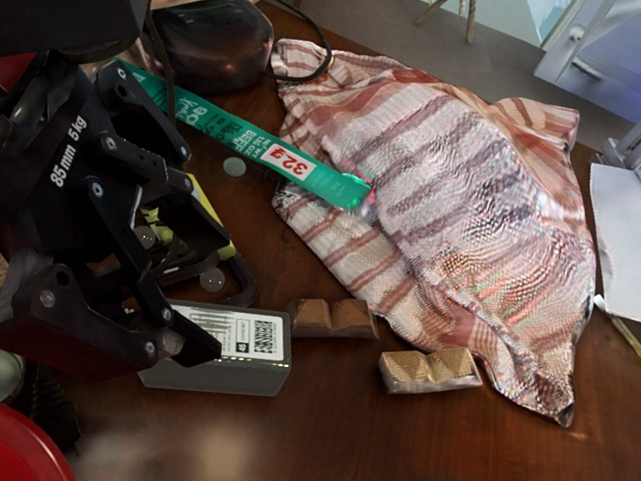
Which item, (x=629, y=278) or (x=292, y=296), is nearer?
(x=292, y=296)

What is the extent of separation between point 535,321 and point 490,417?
3.85 inches

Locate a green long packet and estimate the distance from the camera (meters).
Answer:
(236, 129), 0.457 meters

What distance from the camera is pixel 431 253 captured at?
1.437 ft

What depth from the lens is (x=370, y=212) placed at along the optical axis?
1.532 ft

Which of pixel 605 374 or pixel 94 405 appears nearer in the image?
pixel 94 405

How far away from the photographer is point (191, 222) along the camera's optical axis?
0.283 meters

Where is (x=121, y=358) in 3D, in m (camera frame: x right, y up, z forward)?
(-0.071, -0.042, 0.192)

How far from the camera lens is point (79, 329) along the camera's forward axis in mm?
177

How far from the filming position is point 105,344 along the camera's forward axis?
18.5cm

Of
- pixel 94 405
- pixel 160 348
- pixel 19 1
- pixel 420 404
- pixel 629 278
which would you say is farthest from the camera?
pixel 629 278

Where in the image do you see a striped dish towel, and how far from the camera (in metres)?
(442, 206), 0.443 metres

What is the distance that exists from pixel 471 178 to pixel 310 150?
0.477ft

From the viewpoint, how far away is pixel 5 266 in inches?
13.25

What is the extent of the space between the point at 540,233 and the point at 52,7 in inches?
16.99

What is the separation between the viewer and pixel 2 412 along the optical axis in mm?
245

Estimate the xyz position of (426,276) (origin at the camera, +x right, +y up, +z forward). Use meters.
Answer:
(0.085, -0.029, 0.434)

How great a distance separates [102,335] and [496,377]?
0.307 meters

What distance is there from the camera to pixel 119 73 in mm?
247
